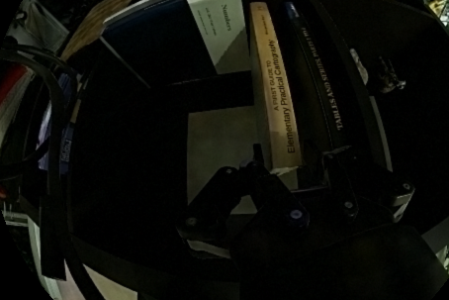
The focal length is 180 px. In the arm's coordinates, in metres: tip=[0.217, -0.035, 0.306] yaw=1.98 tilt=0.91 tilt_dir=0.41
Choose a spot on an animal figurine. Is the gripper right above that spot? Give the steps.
Animal figurine: at (393, 82)
Going straight down, the gripper lands at: (258, 12)
Offset right in the image: about 0.325 m
Offset up in the image: about -0.104 m
Image right, in the arm's axes = (cos(yaw), sin(yaw)) = (cos(1.98), sin(1.98)) = (-0.398, 0.917)
Image up, in the arm's axes = (-sin(yaw), cos(yaw)) = (-0.917, -0.398)
Move = offset right * image right + offset up * image up = 0.325 * (-0.398, 0.917) + (-0.104) * (-0.917, -0.398) = (-0.034, 0.339) m
New position = tip + move = (0.217, -0.035) + (-0.034, 0.339) = (0.183, 0.304) m
Length of the move = sqrt((-0.034)^2 + 0.339^2) = 0.341 m
Lined up (within 0.02 m)? 0.341 >= 0.02, so no
